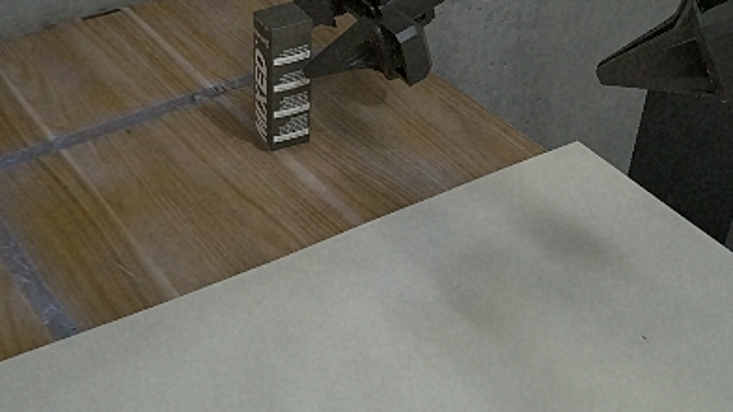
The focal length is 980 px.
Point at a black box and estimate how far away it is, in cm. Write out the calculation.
Position in the image: (293, 96)
Edge pixels: (283, 3), (283, 148)
Apparent span = 148 - 3 = 145 px
Physical span ≈ 14.0 cm
Distance = focal length · physical span / apparent span = 980 · 14.0 / 145 = 94.6 cm
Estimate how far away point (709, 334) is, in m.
0.73
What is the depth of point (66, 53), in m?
1.08
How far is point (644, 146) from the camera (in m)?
1.15
